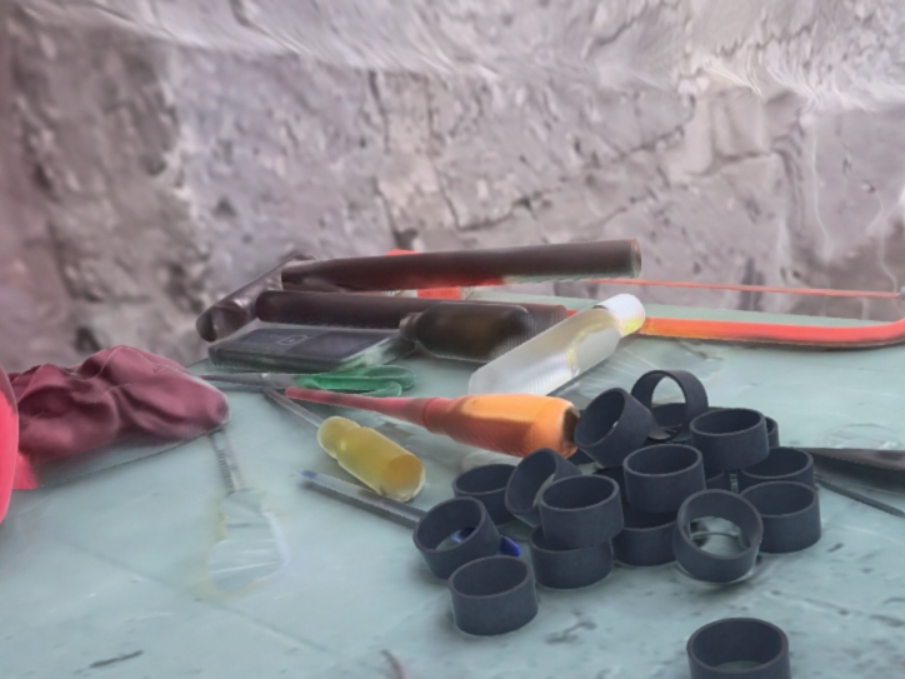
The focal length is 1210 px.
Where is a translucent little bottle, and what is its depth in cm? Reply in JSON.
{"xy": [533, 363], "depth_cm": 60.1}
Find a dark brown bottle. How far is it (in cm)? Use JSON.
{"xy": [450, 329], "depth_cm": 68.4}
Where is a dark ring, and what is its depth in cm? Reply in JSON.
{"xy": [468, 510], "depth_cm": 46.6}
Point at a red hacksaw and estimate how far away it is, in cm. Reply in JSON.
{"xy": [904, 329], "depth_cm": 61.1}
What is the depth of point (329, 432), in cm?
57.2
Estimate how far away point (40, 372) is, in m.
0.638
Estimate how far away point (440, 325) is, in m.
0.689
